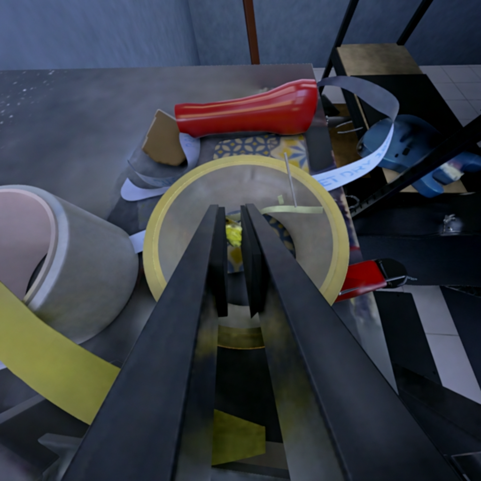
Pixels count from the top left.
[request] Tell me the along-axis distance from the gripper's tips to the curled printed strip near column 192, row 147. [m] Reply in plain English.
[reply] Along where the gripper points, the separation between its tips and the curled printed strip near column 192, row 147 is 0.107 m.
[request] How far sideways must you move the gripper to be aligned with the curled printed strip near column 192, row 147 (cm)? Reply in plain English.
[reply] The horizontal offset in the image from the tool tip to the curled printed strip near column 192, row 147 is 3.5 cm left.
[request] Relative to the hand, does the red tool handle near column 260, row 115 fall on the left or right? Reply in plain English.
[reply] The lateral correction needed for the red tool handle near column 260, row 115 is to the right.
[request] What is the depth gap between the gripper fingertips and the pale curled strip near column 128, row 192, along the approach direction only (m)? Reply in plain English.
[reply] The remaining forward travel before the fingers are even with the pale curled strip near column 128, row 192 is 0.081 m.
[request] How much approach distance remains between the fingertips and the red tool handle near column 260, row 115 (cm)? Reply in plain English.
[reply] Looking down the gripper's axis, the fingertips are behind the red tool handle near column 260, row 115 by 10.2 cm.
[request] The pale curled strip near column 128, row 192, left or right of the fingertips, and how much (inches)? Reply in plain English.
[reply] Laterally, the pale curled strip near column 128, row 192 lies away from the gripper tips by 3.8 in left.
